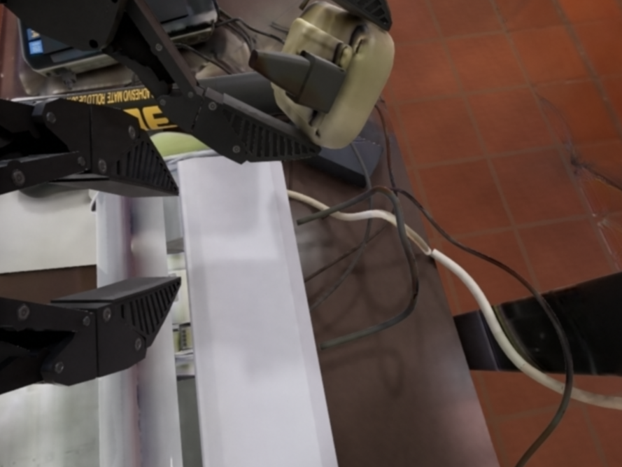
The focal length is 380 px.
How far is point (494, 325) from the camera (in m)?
0.377
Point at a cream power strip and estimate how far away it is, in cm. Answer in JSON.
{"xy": [360, 83], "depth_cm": 20.2}
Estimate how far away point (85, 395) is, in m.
0.340
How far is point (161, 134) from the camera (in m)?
0.337
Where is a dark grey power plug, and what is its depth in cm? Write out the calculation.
Location: (306, 86)
Endpoints: (250, 55), (337, 93)
Size in the image = sqrt((337 - 250)^2 + (93 - 55)^2) = 95 px
Real size: about 5.1 cm
Distance from the camera = focal length * real size / size in the image = 380 * 5.1 / 95 = 20.4 cm
